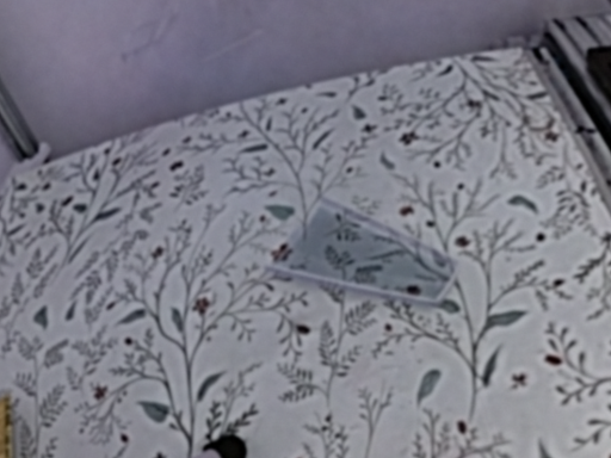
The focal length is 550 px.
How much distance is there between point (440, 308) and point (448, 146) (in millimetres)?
176

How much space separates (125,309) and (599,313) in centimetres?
36.6

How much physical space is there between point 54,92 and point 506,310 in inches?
26.69

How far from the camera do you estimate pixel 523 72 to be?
0.523m

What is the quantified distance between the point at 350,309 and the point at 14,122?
0.607 m

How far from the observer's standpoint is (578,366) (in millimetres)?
287

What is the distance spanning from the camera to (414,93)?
543 mm

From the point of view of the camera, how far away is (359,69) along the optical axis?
0.680 metres

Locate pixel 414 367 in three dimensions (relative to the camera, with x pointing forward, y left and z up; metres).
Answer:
(0.325, -0.066, -0.086)

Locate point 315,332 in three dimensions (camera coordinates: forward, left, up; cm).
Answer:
(36.9, -0.6, -6.9)

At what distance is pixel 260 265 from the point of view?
1.415ft

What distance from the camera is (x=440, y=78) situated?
21.74 inches

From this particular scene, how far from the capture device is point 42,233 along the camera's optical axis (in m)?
0.579

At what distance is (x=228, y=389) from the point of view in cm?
35.9

